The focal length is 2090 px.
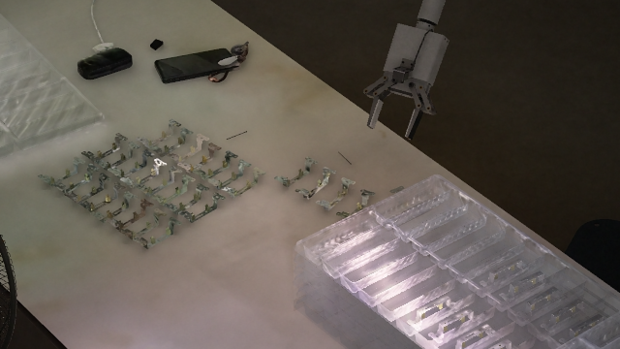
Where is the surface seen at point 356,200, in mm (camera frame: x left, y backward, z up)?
(-94, -4172, -51)

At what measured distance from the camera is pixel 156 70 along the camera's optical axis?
4.562 metres

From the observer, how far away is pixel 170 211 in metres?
4.145

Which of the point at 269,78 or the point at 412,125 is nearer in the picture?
the point at 412,125

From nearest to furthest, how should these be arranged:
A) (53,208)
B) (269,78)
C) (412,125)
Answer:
1. (412,125)
2. (53,208)
3. (269,78)

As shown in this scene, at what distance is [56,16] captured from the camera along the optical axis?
4749 millimetres

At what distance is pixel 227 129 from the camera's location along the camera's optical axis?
4377mm

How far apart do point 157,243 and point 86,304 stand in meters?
0.222

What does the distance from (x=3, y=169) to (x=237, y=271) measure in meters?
0.596

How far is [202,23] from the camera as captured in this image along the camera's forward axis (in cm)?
472.0

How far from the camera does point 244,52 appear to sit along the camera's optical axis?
4604 millimetres

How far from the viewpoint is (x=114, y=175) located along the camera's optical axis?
4245 millimetres

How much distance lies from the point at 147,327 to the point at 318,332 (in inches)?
12.39

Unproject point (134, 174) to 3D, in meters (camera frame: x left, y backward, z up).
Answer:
(0.357, -4.250, 0.001)

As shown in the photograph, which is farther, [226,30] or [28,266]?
[226,30]

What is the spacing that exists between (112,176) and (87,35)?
0.551 metres

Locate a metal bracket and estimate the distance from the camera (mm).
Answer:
(458,316), 3622 mm

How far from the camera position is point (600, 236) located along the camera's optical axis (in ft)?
15.919

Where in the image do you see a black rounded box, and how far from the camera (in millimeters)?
(100, 59), 4556 millimeters
